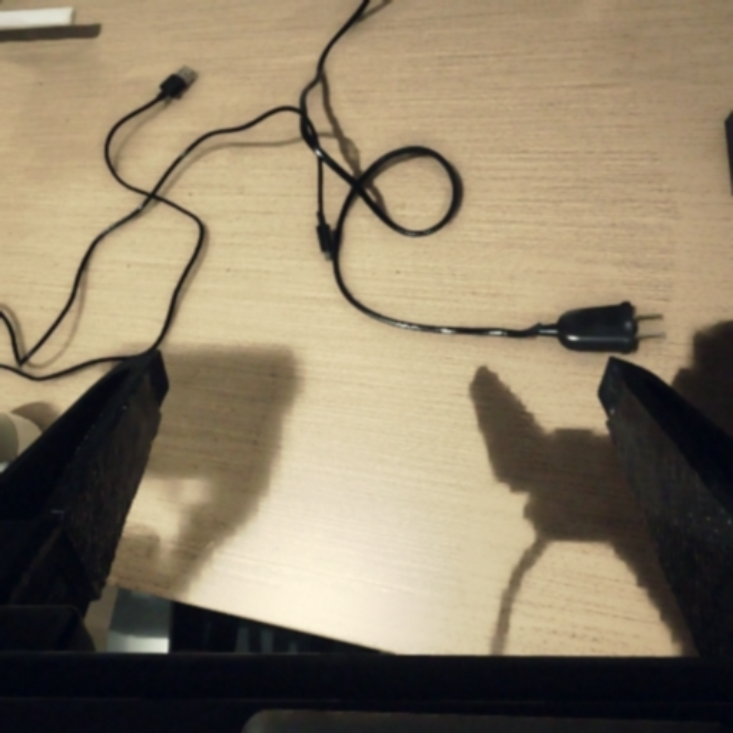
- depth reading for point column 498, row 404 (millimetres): 297
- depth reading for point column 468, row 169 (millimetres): 341
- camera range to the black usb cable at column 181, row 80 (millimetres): 405
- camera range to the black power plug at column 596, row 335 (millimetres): 281
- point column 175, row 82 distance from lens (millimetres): 404
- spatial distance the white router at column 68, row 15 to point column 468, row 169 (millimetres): 351
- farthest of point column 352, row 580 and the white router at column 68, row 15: white router at column 68, row 15
